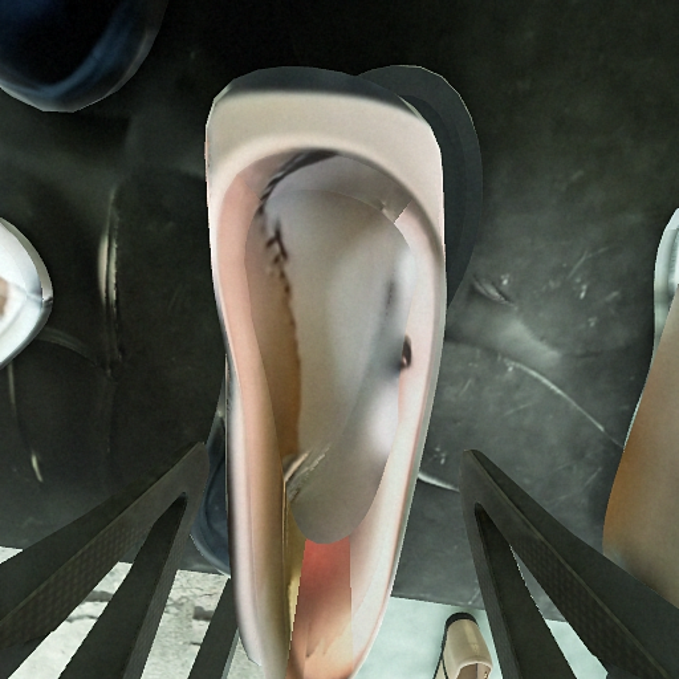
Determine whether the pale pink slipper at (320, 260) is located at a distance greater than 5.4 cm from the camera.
Yes

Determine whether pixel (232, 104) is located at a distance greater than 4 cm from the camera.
Yes

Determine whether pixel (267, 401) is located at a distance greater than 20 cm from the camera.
No

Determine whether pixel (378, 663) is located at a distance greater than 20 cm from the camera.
Yes

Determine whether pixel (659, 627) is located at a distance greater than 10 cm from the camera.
No

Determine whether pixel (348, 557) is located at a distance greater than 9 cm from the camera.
Yes

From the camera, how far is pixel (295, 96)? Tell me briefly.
Depth: 7.9 cm.

